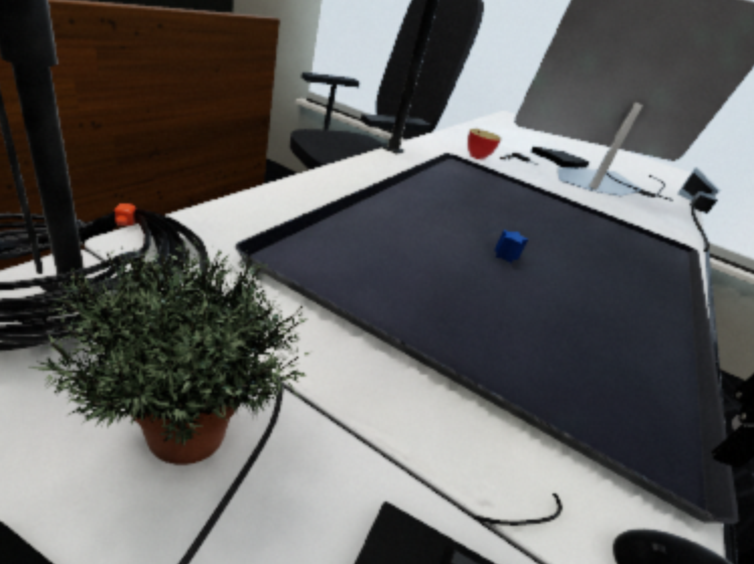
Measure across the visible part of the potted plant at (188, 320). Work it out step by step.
Real size ≈ 13.7 cm
Endpoints: (140, 427), (221, 249)
Size in pixels = √((221 - 140)² + (427 - 249)²) = 196 px
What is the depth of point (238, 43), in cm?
158.1
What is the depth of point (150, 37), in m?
1.315
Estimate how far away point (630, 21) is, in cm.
102.0
